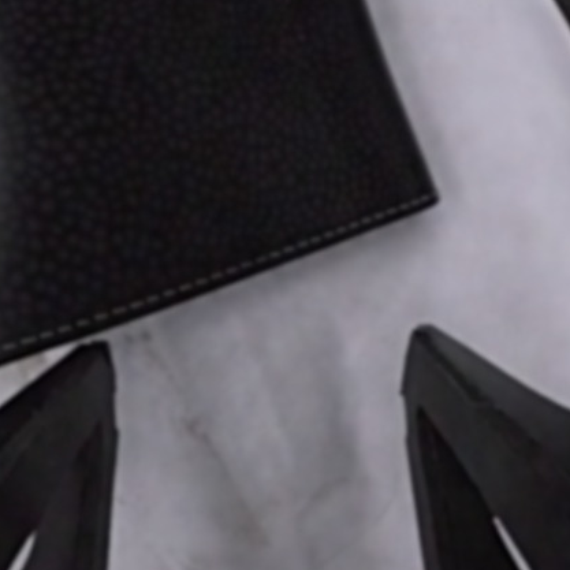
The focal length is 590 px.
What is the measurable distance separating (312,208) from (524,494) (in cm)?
7.0

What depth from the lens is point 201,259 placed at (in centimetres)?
9.9

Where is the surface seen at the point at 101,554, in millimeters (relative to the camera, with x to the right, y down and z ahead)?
(-27, 43, 83)

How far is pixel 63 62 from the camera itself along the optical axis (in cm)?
8.4

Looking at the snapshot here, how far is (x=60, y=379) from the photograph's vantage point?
0.080 m

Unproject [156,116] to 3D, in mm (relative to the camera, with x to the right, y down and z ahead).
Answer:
(-21, -28, 94)

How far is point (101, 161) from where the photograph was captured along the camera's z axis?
8.9 cm

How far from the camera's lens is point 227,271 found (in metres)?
0.102

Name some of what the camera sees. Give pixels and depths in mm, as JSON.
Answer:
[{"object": "black leather wallet", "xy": [141, 92], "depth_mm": 92}]

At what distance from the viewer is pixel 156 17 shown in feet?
0.306

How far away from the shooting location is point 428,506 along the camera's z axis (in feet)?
0.279

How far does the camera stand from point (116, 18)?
0.292 ft
